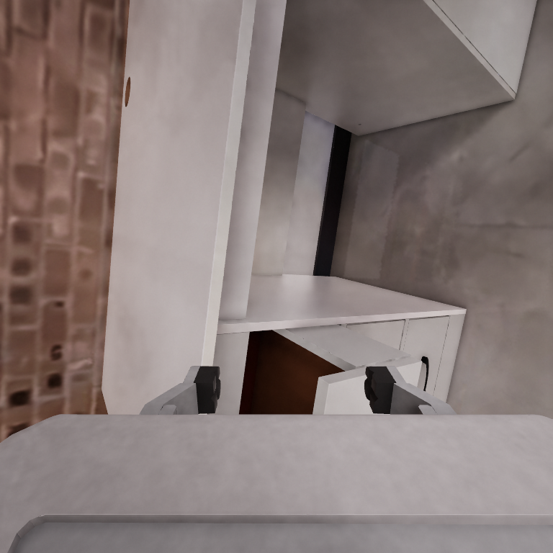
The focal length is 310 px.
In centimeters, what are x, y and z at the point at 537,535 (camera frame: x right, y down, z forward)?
(6.5, 6.5, 7.7)

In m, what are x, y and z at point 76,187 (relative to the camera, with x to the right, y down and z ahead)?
(-0.473, -0.211, 0.729)

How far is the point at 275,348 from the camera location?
0.634 m

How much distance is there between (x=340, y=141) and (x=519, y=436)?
112.8 centimetres

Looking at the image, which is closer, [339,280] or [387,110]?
[387,110]

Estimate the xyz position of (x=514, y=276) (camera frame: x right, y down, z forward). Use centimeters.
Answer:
(54.5, -0.1, 70.6)

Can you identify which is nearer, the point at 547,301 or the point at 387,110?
the point at 547,301

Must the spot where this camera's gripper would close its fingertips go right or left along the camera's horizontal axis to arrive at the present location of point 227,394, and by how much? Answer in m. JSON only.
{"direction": "left", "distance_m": 0.073}

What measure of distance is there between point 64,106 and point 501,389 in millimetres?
1190

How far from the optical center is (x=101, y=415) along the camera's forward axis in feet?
0.374

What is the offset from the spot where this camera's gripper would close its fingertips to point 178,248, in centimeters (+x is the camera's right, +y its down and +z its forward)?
(-12.6, -8.7, 20.2)

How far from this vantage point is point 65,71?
682 millimetres

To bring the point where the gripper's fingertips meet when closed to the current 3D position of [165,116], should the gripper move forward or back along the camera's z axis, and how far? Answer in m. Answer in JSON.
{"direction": "forward", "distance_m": 0.268}

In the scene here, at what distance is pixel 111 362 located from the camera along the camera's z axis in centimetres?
71.5

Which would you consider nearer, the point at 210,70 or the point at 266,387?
the point at 210,70

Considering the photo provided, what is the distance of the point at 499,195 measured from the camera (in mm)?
736

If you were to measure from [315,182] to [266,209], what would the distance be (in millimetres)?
283

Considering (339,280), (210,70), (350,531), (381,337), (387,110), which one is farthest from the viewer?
(339,280)

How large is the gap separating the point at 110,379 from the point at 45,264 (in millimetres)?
309

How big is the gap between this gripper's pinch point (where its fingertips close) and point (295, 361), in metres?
0.428

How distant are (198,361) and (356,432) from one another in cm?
23.3

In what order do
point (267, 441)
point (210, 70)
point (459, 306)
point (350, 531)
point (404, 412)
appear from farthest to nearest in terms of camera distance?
point (459, 306) > point (210, 70) > point (404, 412) > point (267, 441) > point (350, 531)

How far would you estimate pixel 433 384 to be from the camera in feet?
2.472

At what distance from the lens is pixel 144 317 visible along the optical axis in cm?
49.0

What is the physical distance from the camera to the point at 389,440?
0.102 m

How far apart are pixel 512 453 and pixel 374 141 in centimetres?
109.2

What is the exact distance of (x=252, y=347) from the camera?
67.0cm
